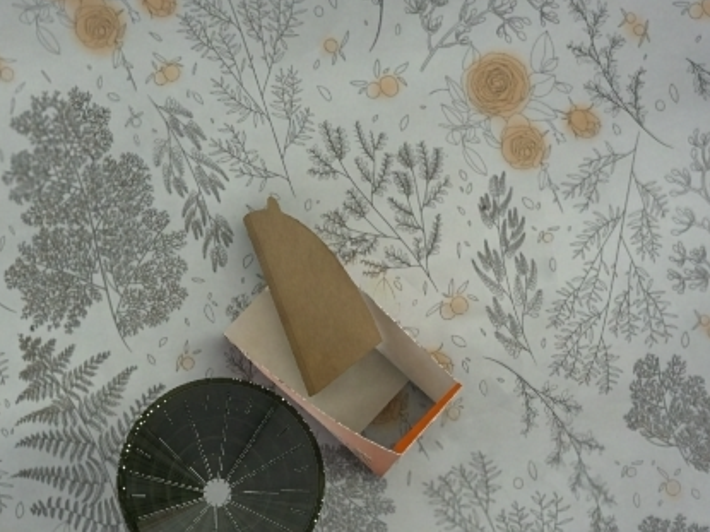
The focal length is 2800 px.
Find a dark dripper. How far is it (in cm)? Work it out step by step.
Location: (173, 478)
Edge pixels: (119, 454), (321, 454)
Apparent size = 321 - 119 = 202 px
Real size: about 10.3 cm
Depth = focal length * real size / apparent size = 2800 * 10.3 / 202 = 142.8 cm
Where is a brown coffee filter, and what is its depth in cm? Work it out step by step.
Location: (286, 260)
Edge pixels: (288, 215), (345, 369)
Apparent size = sqrt((345 - 288)^2 + (369 - 215)^2) = 164 px
Real size: about 9.4 cm
Depth = focal length * real size / apparent size = 2800 * 9.4 / 164 = 160.5 cm
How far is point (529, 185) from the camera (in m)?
1.68
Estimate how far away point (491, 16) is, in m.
1.69
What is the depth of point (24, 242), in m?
1.66
